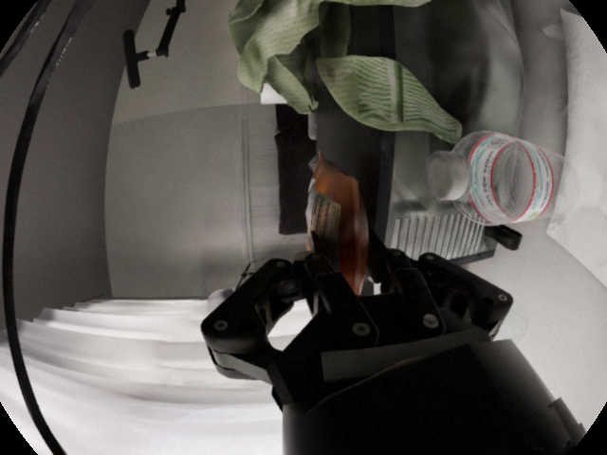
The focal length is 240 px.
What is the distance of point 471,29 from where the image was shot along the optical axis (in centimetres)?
10.3

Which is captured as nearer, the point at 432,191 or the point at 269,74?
the point at 432,191

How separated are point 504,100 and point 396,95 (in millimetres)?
102

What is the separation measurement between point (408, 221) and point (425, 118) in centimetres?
8.8

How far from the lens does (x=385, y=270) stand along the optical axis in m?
0.131

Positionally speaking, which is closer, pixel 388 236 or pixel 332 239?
pixel 332 239

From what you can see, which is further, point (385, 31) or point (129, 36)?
point (129, 36)

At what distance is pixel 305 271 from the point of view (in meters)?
0.121

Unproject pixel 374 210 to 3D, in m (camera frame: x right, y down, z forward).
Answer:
(0.054, -0.013, 0.179)

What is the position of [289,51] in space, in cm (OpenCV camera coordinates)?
(-0.9, -12.1, 13.5)

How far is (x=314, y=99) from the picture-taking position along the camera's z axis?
22.5 cm

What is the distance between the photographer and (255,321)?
0.258 ft

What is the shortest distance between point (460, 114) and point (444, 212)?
0.088 meters

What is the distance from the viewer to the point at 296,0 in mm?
106

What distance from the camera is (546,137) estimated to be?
0.150m

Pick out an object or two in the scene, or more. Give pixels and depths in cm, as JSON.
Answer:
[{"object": "green towel", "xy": [281, 58], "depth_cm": 14.6}]

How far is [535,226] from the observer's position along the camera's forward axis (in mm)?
183

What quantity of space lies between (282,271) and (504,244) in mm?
228
